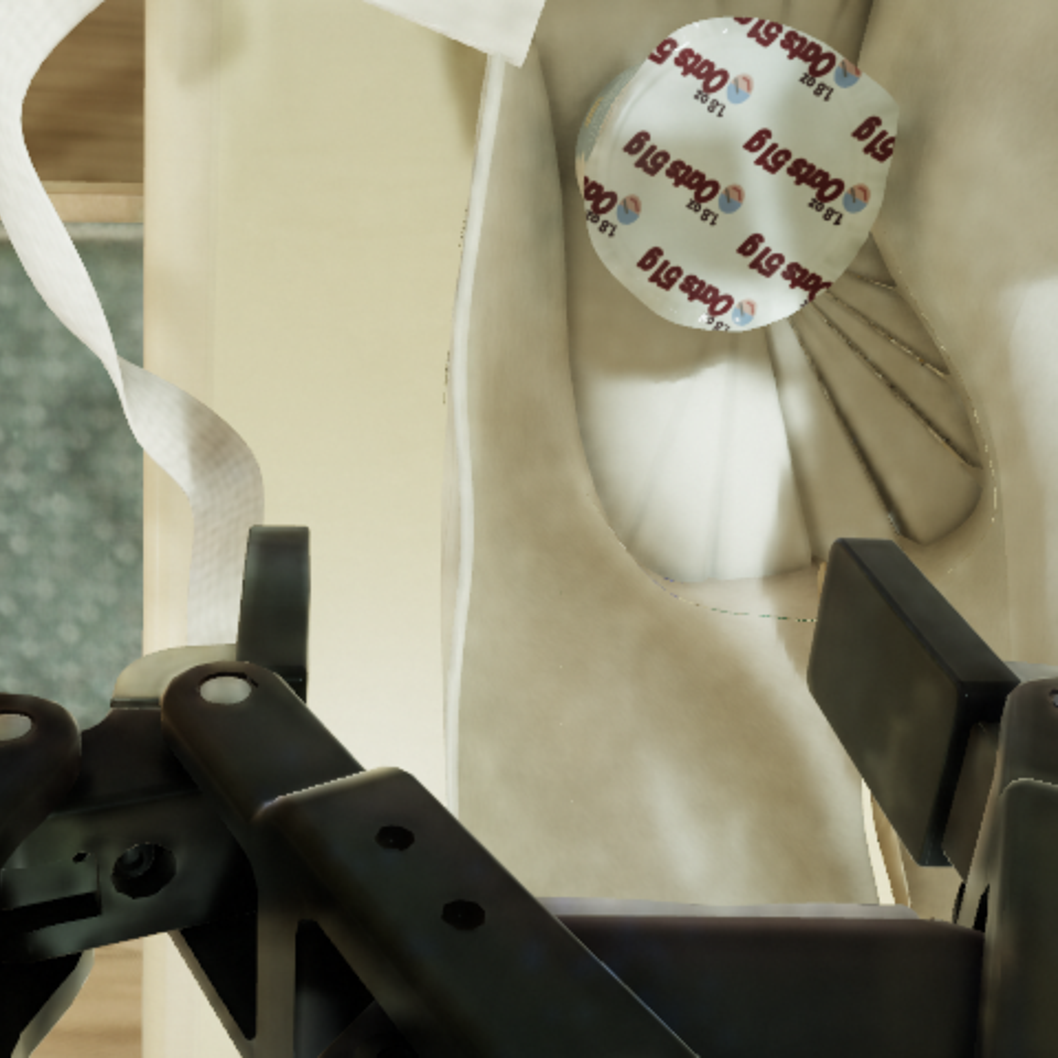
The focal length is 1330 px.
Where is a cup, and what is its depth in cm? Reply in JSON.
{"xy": [790, 192], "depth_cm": 43.6}
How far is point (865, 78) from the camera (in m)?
0.419
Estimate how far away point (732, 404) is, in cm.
54.1
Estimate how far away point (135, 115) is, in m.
1.242
